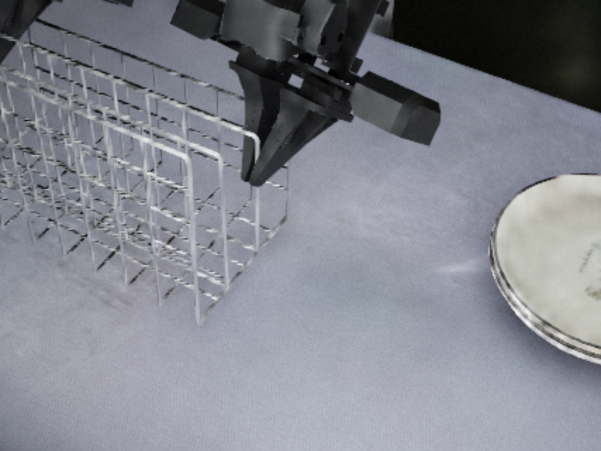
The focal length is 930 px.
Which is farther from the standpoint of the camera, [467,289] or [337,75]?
[467,289]

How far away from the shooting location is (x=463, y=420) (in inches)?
24.69

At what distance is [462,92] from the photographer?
880 mm

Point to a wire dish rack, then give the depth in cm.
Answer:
[9,182], 72.0 cm

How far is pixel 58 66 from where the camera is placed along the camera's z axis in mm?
886

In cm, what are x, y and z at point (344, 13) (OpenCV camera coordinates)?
(2.5, -12.1, 53.3)

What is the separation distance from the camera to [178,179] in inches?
30.82

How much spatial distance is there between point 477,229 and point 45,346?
34.7 centimetres

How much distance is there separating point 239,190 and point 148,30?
25.1 centimetres

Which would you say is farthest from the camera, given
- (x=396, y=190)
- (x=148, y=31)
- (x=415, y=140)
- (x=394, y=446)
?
(x=148, y=31)

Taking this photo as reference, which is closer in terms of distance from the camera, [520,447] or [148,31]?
[520,447]

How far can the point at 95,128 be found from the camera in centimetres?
82.5

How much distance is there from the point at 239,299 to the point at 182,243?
0.07 meters

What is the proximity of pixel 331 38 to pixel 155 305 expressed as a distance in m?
0.26

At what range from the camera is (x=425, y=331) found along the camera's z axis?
2.227 ft

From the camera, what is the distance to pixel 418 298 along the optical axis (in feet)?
2.30

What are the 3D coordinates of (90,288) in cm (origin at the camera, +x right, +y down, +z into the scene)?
(-15.7, 4.7, 69.7)

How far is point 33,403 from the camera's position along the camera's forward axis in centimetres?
62.5
